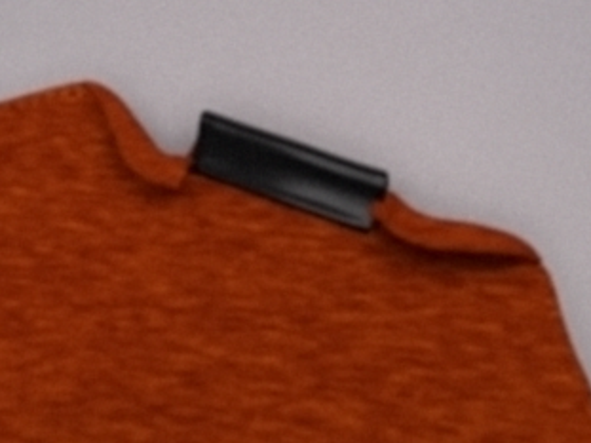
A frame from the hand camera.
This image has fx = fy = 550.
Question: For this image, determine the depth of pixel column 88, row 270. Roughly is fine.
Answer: The distance between the camera and pixel column 88, row 270 comes out to 13 centimeters.

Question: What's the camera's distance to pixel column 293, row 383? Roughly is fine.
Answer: Looking through the camera, pixel column 293, row 383 is about 12 centimeters away.

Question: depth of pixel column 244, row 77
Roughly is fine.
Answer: Relative to the camera, pixel column 244, row 77 sits at a depth of 16 centimeters.

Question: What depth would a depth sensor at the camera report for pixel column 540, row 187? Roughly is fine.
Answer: Measured from the camera, pixel column 540, row 187 is 16 centimeters away.

